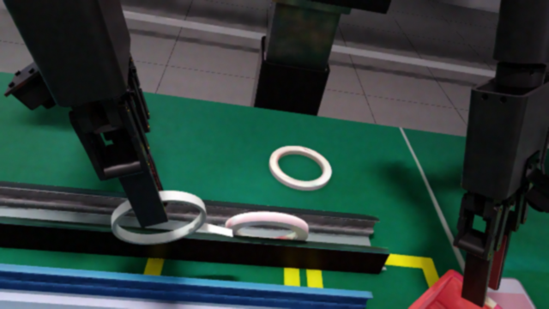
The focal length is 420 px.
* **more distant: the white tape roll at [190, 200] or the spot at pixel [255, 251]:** the spot at pixel [255, 251]
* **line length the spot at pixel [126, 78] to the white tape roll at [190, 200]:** 14.0 cm
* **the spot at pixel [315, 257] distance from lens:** 51.9 cm
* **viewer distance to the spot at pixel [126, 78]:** 25.0 cm
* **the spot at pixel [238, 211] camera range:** 55.3 cm
